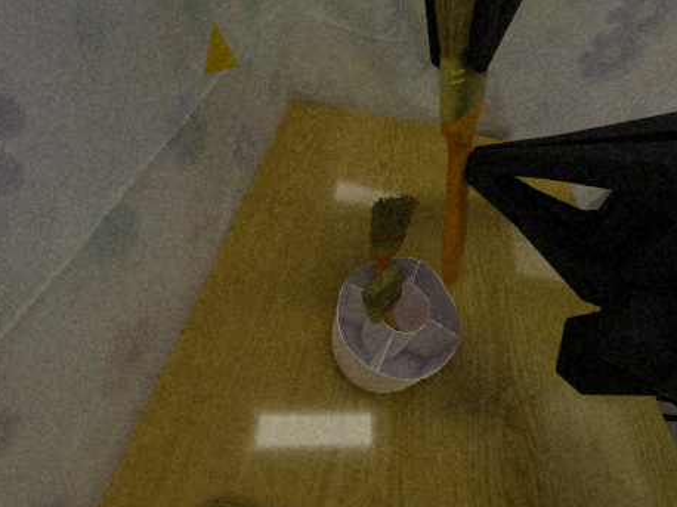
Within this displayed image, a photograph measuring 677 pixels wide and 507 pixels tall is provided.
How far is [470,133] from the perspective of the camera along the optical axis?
0.399ft

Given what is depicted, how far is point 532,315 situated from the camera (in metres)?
0.395

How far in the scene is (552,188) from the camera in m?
0.533

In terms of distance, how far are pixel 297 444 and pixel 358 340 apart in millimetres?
117

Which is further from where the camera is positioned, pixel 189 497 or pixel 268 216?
pixel 268 216

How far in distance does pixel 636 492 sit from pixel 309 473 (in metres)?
0.356

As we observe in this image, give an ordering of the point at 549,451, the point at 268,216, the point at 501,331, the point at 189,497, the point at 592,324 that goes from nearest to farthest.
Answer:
the point at 592,324 < the point at 189,497 < the point at 549,451 < the point at 501,331 < the point at 268,216

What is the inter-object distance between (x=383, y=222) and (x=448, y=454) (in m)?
0.262

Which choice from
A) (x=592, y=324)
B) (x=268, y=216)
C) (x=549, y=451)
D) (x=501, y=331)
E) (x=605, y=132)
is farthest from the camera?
(x=268, y=216)

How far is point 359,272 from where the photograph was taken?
31.6cm

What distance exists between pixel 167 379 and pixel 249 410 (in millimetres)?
93

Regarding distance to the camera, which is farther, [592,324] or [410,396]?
[410,396]

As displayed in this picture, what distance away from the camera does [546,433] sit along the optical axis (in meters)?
0.324

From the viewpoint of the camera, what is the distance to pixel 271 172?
0.502 m

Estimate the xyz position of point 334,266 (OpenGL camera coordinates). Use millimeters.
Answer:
(0, -16, -419)

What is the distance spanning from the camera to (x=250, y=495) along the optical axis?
296mm

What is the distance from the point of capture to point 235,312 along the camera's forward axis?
380 millimetres

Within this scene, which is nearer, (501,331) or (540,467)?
(540,467)

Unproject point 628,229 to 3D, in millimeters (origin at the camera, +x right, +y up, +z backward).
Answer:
(104, 9, -91)

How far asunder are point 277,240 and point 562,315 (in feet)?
1.422

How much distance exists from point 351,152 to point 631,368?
51.2cm

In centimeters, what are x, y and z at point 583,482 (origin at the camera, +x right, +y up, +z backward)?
(26.9, -24.8, -30.3)

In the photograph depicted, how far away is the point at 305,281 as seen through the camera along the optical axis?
15.95 inches
